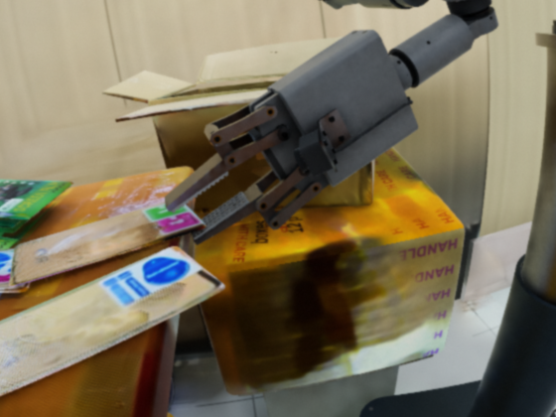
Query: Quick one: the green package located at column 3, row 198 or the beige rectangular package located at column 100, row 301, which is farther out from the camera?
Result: the green package
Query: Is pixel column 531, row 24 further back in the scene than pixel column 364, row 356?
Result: yep
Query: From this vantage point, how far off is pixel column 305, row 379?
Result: 648 mm
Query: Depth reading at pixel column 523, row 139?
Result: 1288 mm
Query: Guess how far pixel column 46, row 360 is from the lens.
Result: 170 mm
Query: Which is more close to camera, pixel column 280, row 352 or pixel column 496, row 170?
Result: pixel column 280, row 352
